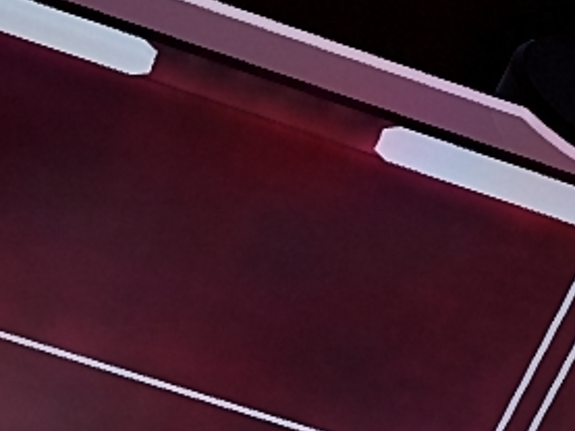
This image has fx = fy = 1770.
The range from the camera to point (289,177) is 17.4 centimetres.
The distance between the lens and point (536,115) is 19.0 centimetres.
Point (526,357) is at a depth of 18.4 centimetres.
